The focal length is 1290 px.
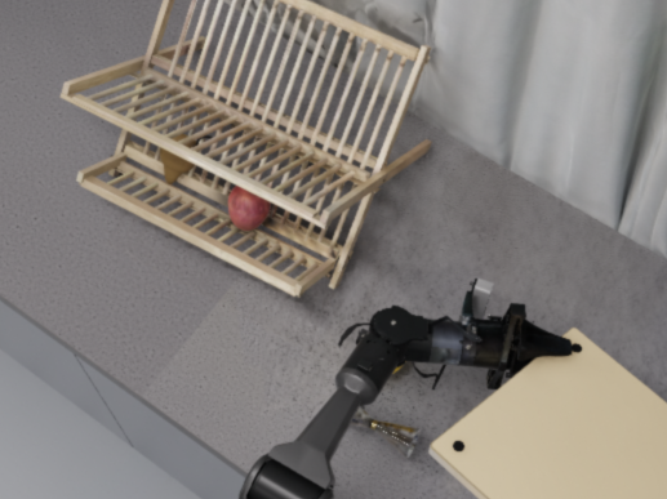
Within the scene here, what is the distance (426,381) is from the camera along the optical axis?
1893mm

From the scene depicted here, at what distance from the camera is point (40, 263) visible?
2006 mm

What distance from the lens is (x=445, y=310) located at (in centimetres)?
194.0

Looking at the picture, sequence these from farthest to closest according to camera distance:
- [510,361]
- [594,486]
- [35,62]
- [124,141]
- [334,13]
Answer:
[35,62] → [124,141] → [334,13] → [510,361] → [594,486]

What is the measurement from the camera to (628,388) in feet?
5.343

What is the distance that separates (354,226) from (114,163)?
0.398 metres

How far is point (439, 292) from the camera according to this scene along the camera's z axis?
195.3cm

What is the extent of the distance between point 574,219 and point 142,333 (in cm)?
68.5

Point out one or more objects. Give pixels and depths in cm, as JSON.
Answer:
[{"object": "dish rack", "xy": [310, 239], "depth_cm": 194.4}, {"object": "light wooden cutting board", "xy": [632, 484], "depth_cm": 154.1}, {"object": "silver metal jigger", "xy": [398, 440], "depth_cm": 181.7}]

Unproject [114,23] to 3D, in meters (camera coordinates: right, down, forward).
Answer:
(-0.378, -0.389, 2.199)

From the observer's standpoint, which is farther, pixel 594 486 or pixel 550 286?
pixel 550 286

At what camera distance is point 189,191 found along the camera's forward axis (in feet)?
6.722

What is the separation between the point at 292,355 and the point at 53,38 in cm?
72.3

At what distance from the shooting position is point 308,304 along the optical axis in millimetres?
1954

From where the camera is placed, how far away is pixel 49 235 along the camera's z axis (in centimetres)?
202.7

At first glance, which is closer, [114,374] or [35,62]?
[114,374]

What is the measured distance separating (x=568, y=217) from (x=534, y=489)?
1.941 ft

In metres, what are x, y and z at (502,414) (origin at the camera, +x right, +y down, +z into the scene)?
(0.206, 0.202, 1.585)
